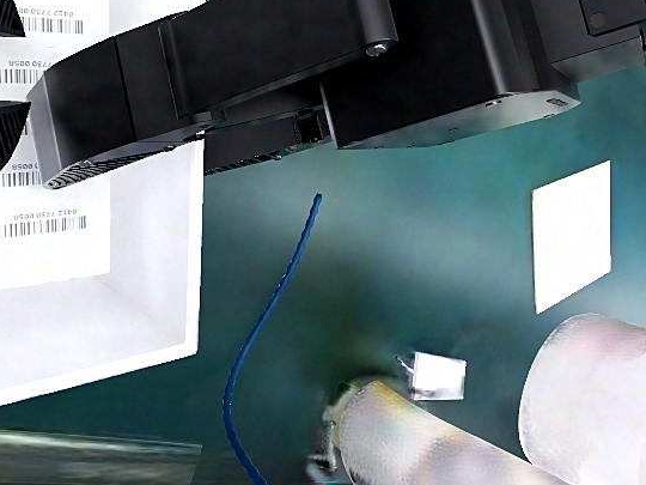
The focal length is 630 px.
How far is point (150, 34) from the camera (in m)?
0.151
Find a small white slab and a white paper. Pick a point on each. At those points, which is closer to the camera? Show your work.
Small white slab: pixel (445, 383), depth ≈ 41.6 cm
White paper: pixel (565, 214), depth ≈ 47.7 cm
Compare the depths: 41.6 < 47.7
Closer: small white slab
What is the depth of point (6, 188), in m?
0.201
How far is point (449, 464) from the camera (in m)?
0.287
